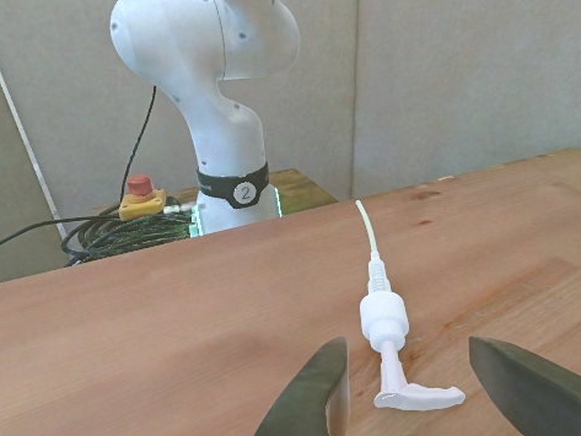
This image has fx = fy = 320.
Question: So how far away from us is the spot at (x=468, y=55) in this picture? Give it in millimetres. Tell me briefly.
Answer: The spot at (x=468, y=55) is at a depth of 660 millimetres.

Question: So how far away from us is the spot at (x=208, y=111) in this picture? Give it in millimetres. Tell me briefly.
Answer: The spot at (x=208, y=111) is at a depth of 459 millimetres.

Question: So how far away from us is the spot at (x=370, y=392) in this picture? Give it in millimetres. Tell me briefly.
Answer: The spot at (x=370, y=392) is at a depth of 170 millimetres.

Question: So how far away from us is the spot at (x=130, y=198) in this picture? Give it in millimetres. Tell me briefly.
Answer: The spot at (x=130, y=198) is at a depth of 654 millimetres.

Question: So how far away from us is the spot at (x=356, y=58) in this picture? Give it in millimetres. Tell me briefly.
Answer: The spot at (x=356, y=58) is at a depth of 1036 millimetres.

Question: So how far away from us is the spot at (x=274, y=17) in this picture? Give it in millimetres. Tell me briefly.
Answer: The spot at (x=274, y=17) is at a depth of 412 millimetres.

